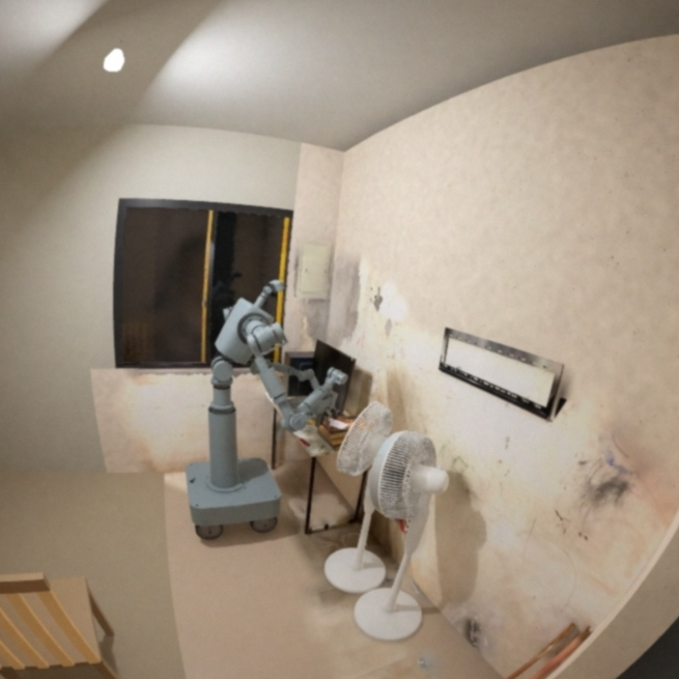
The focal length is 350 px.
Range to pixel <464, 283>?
1.44 metres
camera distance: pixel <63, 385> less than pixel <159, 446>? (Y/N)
Y
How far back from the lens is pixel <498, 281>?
1.27 metres
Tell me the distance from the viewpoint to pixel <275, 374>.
1.44 metres
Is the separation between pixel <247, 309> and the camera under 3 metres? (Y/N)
Y
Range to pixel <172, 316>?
2.25 metres
